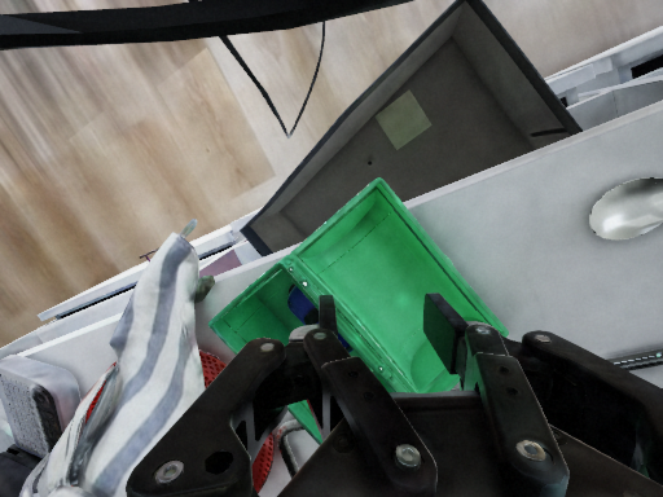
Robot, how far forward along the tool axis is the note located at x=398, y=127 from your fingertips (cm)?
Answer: around 26.9 centimeters
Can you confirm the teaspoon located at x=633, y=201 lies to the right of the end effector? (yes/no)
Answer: yes
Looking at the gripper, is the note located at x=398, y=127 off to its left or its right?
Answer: right
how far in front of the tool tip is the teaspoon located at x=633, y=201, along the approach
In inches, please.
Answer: around 1.6 inches
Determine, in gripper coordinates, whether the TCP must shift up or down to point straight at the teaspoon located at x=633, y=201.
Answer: up
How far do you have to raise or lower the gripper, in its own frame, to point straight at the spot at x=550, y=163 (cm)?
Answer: up by 7.2 centimeters
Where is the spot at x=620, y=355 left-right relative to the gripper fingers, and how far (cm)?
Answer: right by 18.5 centimeters
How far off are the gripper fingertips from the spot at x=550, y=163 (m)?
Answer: around 0.146 meters
